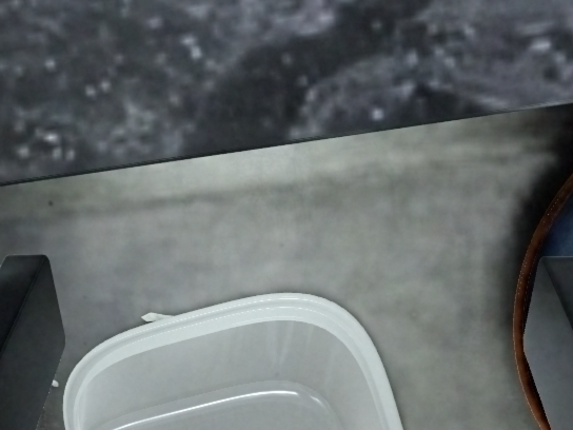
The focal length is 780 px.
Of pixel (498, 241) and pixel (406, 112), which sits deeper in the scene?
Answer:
Pixel (498, 241).
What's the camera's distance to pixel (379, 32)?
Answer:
218 millimetres.
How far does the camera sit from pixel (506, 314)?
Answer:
380 millimetres.
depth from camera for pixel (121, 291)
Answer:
392 millimetres.
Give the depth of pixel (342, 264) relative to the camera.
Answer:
381 millimetres.
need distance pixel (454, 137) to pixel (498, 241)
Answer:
56 millimetres.
